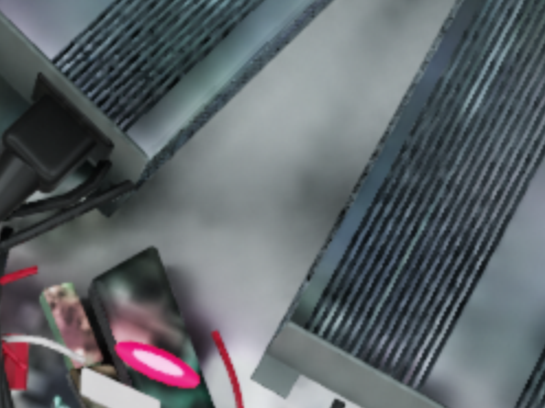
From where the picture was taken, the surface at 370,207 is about 37 inches away.
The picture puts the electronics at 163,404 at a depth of 37 inches.
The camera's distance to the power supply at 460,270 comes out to 37 inches.
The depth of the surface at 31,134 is 37 inches.
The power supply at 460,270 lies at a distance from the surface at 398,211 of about 1 inch.
